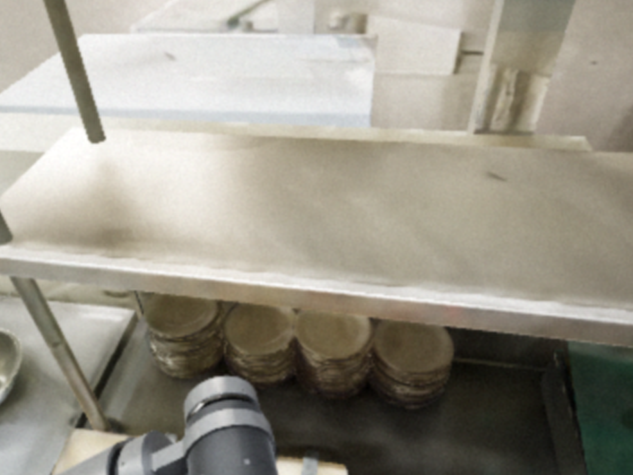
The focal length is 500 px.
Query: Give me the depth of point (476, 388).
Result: 96.2 centimeters or so.
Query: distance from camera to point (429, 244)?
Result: Roughly 56.0 centimeters.
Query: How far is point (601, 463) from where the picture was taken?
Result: Estimated at 73.2 centimeters.
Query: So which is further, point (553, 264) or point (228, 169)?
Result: Looks like point (228, 169).
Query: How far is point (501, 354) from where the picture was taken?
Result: Around 99.1 centimeters.
